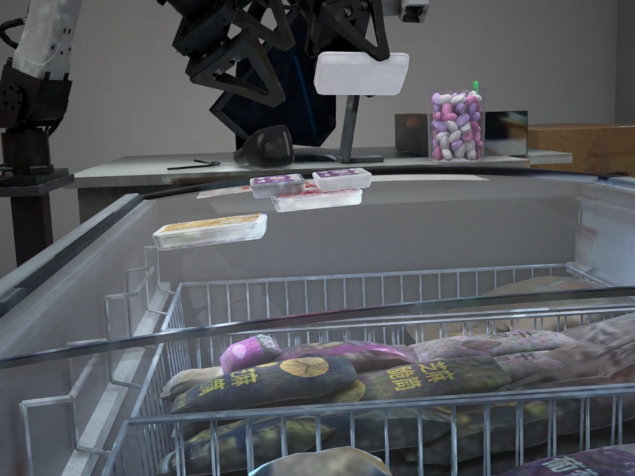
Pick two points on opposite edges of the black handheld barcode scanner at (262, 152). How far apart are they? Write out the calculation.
Physical span ≈ 6.4 cm
Edges: (258, 130), (266, 168)
Apparent span = √((266 - 258)² + (168 - 130)²) = 39 px
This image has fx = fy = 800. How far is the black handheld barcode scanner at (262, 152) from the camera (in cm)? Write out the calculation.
Depth = focal length · physical span / apparent span = 800 · 6.4 / 39 = 131.3 cm
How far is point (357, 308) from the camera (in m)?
0.406
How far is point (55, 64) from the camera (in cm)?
106.1
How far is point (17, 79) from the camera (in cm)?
105.4
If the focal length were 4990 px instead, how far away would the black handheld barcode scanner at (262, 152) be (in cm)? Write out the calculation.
Depth = focal length · physical span / apparent span = 4990 · 6.4 / 39 = 818.9 cm
